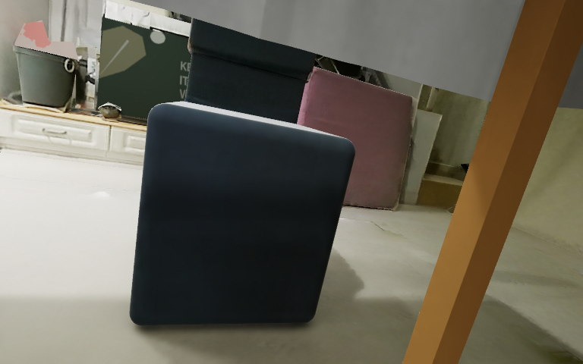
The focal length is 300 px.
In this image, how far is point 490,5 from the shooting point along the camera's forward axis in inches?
16.75

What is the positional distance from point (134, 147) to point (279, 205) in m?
1.364

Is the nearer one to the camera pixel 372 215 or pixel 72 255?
pixel 72 255

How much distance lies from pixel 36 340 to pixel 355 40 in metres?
0.718

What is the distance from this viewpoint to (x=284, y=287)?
0.642 meters

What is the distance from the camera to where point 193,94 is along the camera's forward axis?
0.888m

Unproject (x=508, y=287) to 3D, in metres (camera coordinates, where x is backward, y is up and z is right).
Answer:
(-1.144, -0.406, 0.836)

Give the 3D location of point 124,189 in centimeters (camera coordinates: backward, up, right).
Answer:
(-133.4, -3.2, -75.3)

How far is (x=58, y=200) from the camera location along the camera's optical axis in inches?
42.70

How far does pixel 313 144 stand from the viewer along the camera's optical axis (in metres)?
0.574

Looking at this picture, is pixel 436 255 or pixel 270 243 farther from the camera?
pixel 436 255

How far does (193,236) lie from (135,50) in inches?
58.68

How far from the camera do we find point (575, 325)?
0.957 meters

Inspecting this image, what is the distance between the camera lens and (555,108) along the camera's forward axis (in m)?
0.364

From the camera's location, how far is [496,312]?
0.936 meters

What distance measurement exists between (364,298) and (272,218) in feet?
1.491

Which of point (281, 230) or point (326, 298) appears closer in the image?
point (281, 230)
